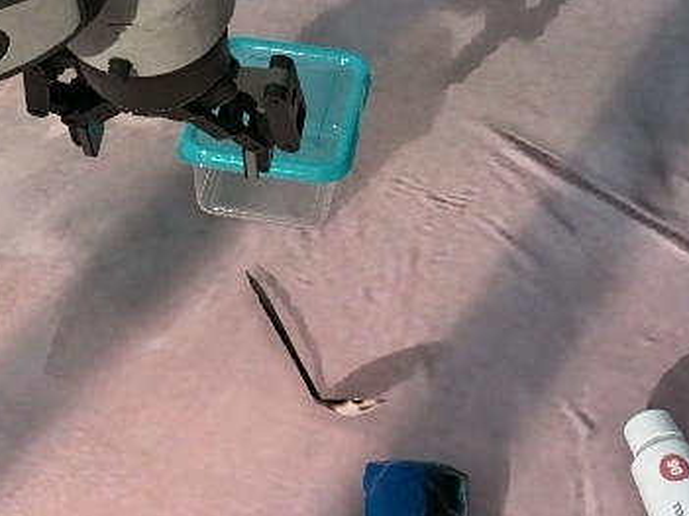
<question>Need to know if the spot at pixel (203, 22) is further from the camera than the spoon at (348, 409). (Y/N)</question>
<answer>N</answer>
<question>From where this photo was taken, how far away is the spot at pixel (120, 73) in meters?</question>
<answer>0.722</answer>
<question>how far away is the spot at pixel (397, 481) from the camera in this shot
(Unit: meters)</question>
<answer>0.826</answer>
<question>So how far is the spot at pixel (203, 22) from the spoon at (348, 409) in meters?</question>
<answer>0.252</answer>
<question>From the spot at pixel (299, 120), how far is the spot at pixel (63, 93) in meters?</question>
<answer>0.128</answer>
<question>distance camera the spot at pixel (326, 409)
(Unit: meters)</question>
<answer>0.891</answer>
